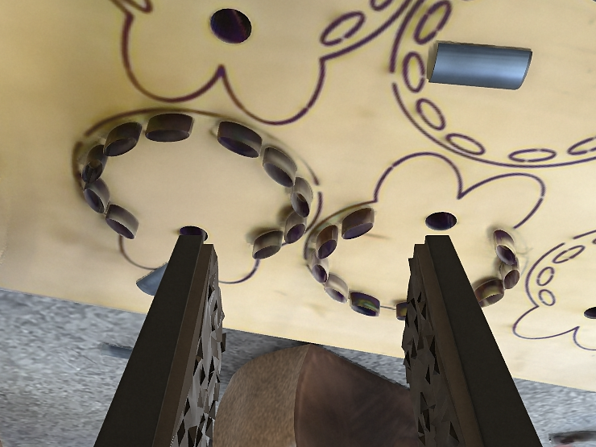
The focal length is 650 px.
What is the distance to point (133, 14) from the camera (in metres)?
0.17

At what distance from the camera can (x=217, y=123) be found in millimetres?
194

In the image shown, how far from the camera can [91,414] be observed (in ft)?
1.52

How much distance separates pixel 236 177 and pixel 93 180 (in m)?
0.05

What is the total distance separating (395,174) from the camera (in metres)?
0.21

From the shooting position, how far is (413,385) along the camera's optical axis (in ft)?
0.37

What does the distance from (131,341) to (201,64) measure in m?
0.22

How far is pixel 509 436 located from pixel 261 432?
27.1cm

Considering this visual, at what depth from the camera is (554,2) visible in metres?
0.15

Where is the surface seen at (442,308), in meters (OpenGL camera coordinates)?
(0.022, -0.013, -0.098)

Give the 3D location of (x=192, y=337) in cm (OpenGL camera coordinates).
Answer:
(-1.5, -1.6, -9.3)

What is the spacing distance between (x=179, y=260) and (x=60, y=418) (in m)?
0.42

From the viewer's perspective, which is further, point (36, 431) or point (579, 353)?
point (36, 431)

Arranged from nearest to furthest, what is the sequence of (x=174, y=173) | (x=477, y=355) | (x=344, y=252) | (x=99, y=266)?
1. (x=477, y=355)
2. (x=174, y=173)
3. (x=344, y=252)
4. (x=99, y=266)

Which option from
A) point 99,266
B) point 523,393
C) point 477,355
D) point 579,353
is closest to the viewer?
point 477,355

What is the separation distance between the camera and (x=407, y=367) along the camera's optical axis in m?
0.12

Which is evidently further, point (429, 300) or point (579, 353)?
point (579, 353)

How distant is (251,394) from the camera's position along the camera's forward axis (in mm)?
354

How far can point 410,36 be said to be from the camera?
16.4cm

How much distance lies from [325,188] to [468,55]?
2.66 inches

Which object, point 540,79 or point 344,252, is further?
point 344,252

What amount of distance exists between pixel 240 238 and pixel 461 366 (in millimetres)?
161

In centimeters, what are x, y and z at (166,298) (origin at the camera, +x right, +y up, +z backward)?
(-2.0, -1.1, -9.9)
